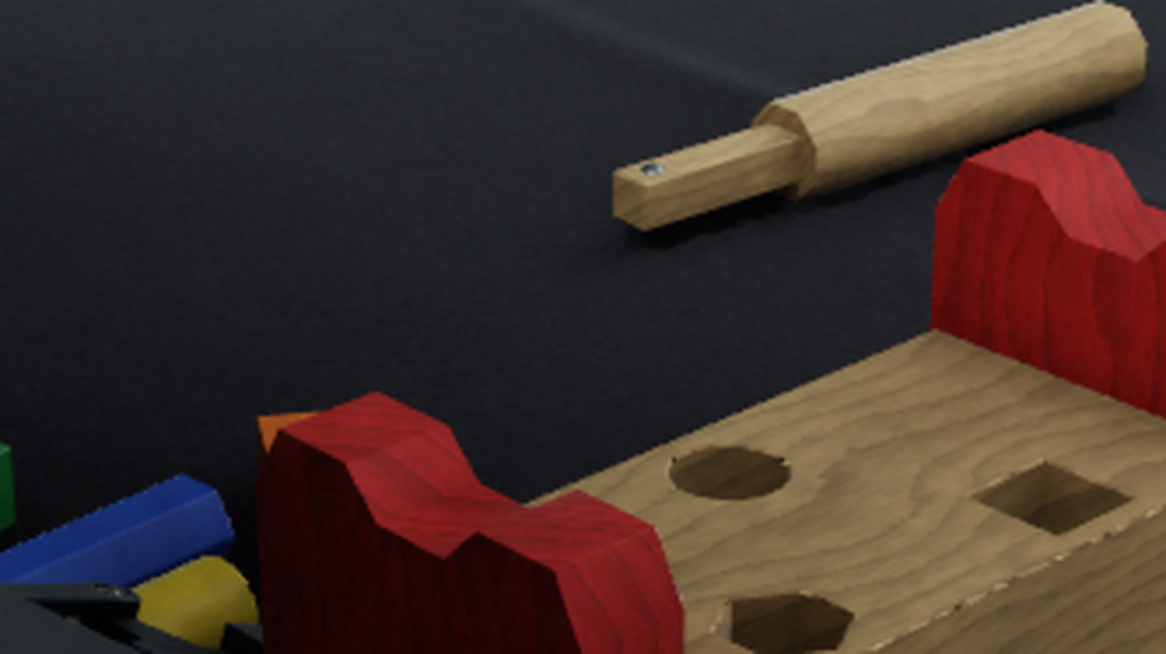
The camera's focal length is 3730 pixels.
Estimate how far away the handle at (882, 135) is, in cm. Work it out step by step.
Actual size ≈ 2.0 cm
Edges: (862, 73), (894, 170)
Size in pixels = sqrt((894 - 862)^2 + (170 - 73)^2) = 102 px
Depth = focal length * actual size / size in pixels = 3730 * 2.0 / 102 = 73.1 cm
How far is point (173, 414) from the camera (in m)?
0.66
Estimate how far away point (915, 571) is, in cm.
47.1
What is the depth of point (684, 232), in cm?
72.1
